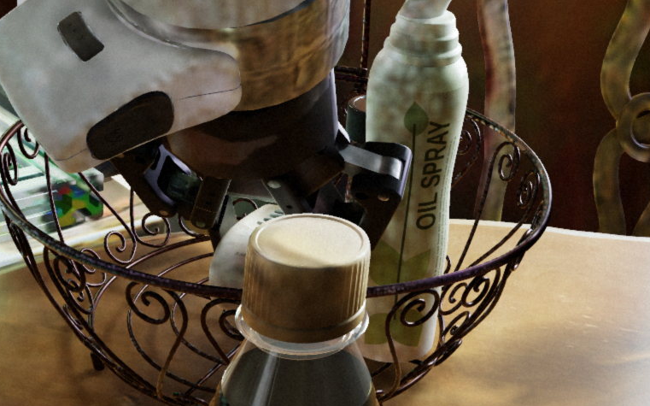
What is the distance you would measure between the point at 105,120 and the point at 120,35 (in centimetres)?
3.1

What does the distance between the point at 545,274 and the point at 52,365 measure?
13.06 inches

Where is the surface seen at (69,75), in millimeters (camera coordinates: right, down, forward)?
(-87, -43, 360)

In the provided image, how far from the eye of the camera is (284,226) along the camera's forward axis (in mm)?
283

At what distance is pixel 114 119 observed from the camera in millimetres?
355

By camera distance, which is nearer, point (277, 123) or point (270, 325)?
point (270, 325)

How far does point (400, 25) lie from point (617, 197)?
85.1 centimetres

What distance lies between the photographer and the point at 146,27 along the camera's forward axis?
355mm

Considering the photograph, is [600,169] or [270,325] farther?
[600,169]

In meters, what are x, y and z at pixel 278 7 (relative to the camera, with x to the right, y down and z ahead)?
(-0.015, -0.064, 0.343)

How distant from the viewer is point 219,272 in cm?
48.3

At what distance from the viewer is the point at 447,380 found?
1.945 feet

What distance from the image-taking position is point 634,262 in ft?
2.43

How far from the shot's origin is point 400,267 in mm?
556

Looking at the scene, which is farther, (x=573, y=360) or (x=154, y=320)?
(x=573, y=360)

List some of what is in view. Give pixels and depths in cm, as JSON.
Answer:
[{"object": "dark wire basket", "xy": [16, 222], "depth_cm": 49.1}]

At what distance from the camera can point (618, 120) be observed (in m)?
1.28

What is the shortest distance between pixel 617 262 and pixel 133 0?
0.49 meters
